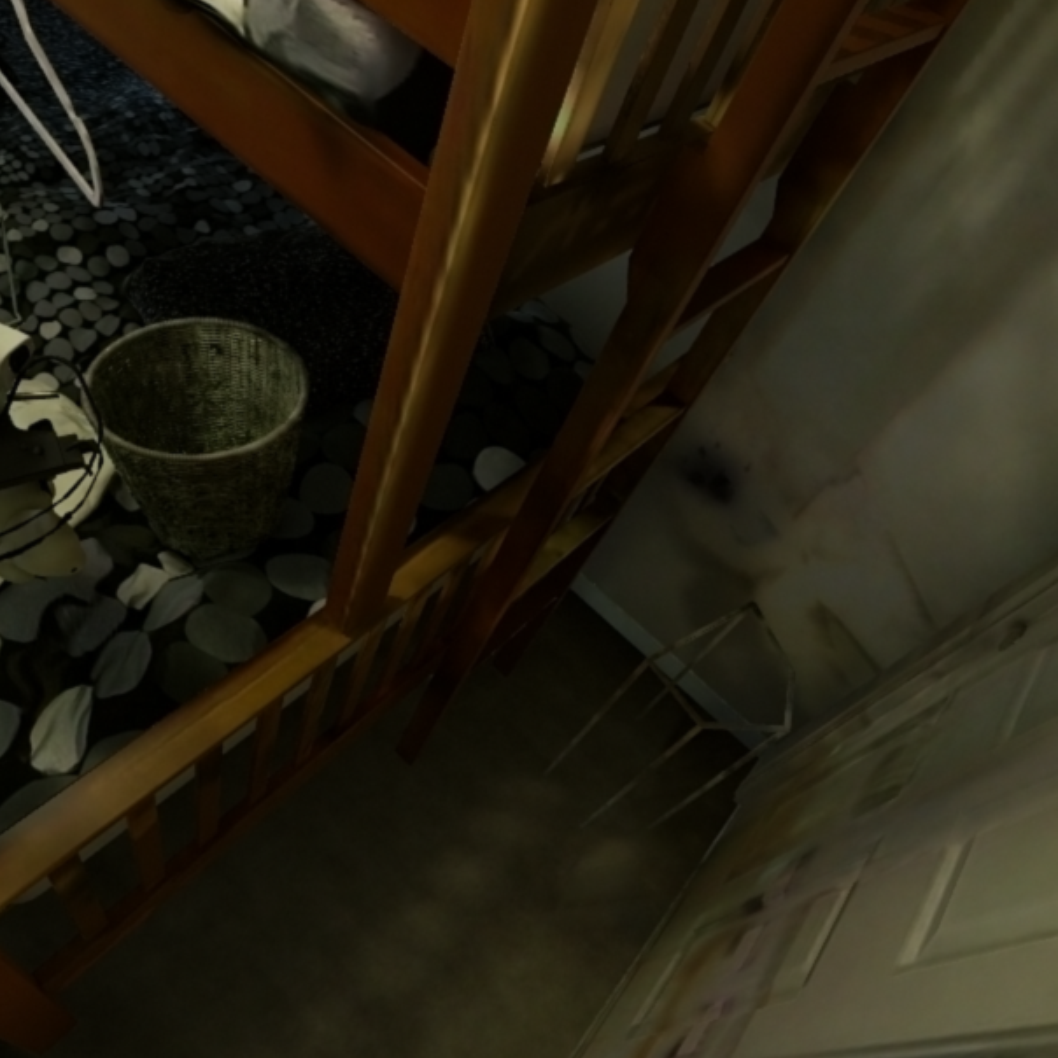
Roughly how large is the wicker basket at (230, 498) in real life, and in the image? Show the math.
True size ≈ 33.4 cm
Edge pixels: (180, 318), (243, 549)
Size in the image = √((243 − 180)² + (549 − 318)²) = 239 px
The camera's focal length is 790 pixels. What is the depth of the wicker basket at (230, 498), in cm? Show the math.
Depth = focal length × true size / size in the image = 790 × 33.4 / 239 = 110.4 cm
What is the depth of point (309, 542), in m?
1.23
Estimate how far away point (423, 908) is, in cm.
175.4
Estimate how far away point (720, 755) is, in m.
2.18
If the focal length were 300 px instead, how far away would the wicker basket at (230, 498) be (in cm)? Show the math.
Depth = focal length × true size / size in the image = 300 × 33.4 / 239 = 41.9 cm
